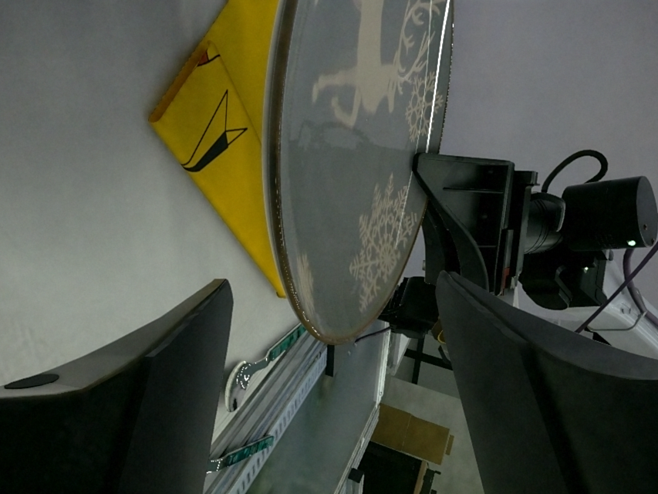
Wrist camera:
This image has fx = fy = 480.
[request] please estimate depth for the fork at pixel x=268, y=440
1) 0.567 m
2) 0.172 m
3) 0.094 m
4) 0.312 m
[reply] 1) 0.567 m
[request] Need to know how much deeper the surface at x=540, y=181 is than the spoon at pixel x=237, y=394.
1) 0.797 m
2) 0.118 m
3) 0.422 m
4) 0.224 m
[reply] 3) 0.422 m
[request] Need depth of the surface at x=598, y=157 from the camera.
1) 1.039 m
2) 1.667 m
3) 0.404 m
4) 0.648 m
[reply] 3) 0.404 m
